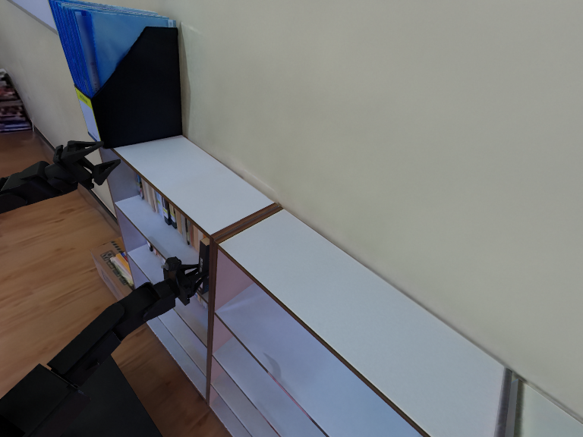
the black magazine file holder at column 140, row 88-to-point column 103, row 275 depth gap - 33.8 inches.
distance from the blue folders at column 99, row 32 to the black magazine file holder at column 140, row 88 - 6.3 inches.
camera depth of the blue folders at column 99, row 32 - 25.1 inches.
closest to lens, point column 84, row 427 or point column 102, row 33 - Point column 102, row 33.
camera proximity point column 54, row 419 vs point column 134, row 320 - Point column 54, row 419.
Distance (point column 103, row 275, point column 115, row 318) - 51.6 inches.
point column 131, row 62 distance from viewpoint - 28.6 inches.
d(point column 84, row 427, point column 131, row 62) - 51.4 inches.
